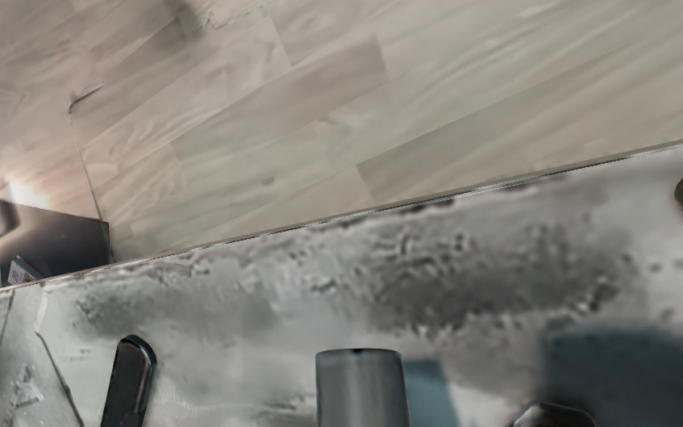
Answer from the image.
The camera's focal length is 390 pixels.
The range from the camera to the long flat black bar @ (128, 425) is 18 cm.
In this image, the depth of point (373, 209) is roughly 13 cm.
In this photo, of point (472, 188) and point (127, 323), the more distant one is point (127, 323).
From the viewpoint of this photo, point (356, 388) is 9 cm away.
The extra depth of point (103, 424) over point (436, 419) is 6 cm.
